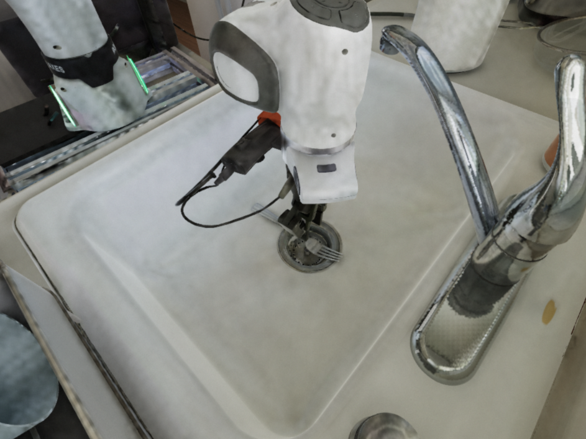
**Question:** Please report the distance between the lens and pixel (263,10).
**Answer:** 29.3 cm

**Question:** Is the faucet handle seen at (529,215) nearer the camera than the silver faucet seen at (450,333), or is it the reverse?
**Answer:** The faucet handle

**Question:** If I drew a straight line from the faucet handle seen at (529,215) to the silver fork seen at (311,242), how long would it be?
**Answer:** 38.6 cm

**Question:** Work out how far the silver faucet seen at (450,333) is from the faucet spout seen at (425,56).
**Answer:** 26.4 cm

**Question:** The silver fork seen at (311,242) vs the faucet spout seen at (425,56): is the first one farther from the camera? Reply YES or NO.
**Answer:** YES

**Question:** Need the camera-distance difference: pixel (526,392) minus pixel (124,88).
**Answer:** -35.5 cm

